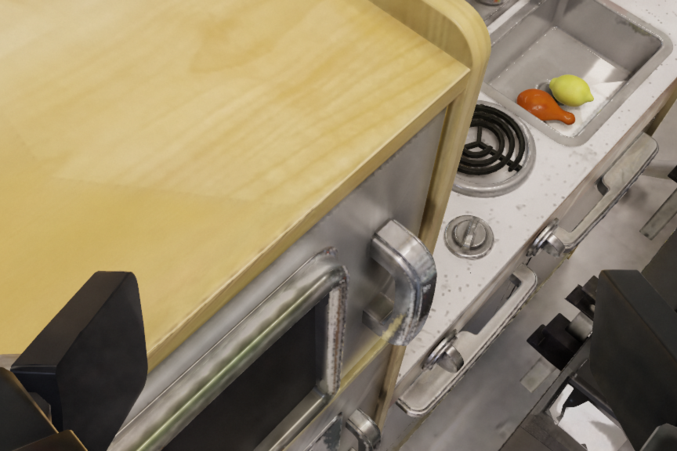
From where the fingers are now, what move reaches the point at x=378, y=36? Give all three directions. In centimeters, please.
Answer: Right 0 cm, up 3 cm, forward 16 cm
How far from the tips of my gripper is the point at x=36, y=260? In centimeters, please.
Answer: 14 cm
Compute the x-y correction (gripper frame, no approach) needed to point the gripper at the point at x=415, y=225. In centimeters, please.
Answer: Right 3 cm, down 8 cm
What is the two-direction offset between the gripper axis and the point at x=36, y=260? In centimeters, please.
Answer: Left 11 cm, down 3 cm
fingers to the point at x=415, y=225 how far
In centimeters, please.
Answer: 24 cm
